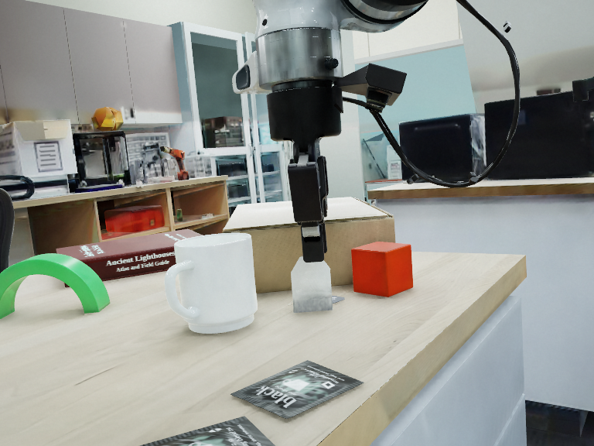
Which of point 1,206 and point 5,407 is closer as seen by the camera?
point 5,407

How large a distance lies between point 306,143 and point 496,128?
1.712m

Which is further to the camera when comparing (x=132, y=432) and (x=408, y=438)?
(x=408, y=438)

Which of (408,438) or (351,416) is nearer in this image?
(351,416)

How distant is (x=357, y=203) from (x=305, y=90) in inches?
13.92

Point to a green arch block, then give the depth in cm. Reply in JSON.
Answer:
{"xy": [96, 298], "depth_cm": 66.9}

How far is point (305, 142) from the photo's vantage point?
53.8 cm

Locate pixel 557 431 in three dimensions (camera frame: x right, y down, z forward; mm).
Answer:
(904, 724, 1910)

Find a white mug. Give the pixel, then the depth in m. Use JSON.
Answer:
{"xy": [227, 293], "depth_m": 0.533}

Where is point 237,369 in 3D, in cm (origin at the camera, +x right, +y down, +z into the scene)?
(-4.9, 11.9, 44.7)

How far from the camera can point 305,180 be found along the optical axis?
1.688 feet

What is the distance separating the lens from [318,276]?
589 mm

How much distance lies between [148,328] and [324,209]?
227 mm

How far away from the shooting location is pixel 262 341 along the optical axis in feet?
1.670

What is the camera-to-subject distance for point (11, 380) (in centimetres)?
46.8

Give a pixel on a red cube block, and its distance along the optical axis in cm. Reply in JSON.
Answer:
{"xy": [390, 270], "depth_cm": 61.5}

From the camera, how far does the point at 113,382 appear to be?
0.443 metres

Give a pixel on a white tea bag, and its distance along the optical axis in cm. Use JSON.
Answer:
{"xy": [309, 286], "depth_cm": 58.7}

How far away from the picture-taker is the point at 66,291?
0.804 meters

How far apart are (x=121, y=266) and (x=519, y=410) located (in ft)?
2.014

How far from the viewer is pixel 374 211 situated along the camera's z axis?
0.726 meters
